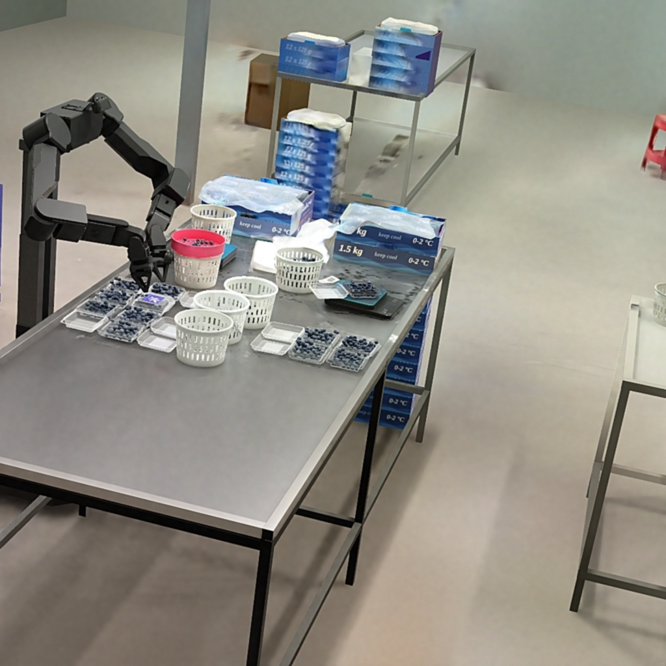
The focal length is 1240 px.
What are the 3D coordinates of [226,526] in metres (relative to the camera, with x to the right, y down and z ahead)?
(-0.251, 0.453, 2.912)

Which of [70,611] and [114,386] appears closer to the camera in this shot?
[114,386]

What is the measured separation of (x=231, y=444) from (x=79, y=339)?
77.4 centimetres

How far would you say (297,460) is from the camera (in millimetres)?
3275

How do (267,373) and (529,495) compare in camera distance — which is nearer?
(267,373)

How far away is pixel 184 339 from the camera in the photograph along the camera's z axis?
3.721m

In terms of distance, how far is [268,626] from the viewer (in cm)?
402.0

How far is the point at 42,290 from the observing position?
14.647 feet

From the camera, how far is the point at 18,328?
4493 millimetres

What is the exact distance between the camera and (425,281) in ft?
15.480

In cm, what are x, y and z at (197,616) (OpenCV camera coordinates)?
(-43.9, 91.6, 402.1)

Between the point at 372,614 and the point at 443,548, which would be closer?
the point at 372,614

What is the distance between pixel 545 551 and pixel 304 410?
153.1cm

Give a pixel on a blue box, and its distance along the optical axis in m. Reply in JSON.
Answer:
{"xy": [415, 264], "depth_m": 4.778}

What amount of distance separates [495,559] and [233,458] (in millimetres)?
1658

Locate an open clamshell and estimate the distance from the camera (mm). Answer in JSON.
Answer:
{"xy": [156, 341], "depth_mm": 3877}

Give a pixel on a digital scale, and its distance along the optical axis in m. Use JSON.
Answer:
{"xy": [389, 304], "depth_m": 4.385}

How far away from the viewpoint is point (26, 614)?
3916 mm

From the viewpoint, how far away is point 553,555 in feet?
15.229

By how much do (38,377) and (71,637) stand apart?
86.6cm

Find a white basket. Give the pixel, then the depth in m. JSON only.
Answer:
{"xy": [222, 222], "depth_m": 4.738}

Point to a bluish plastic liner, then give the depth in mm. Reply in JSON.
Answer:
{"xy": [216, 196], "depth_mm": 4869}
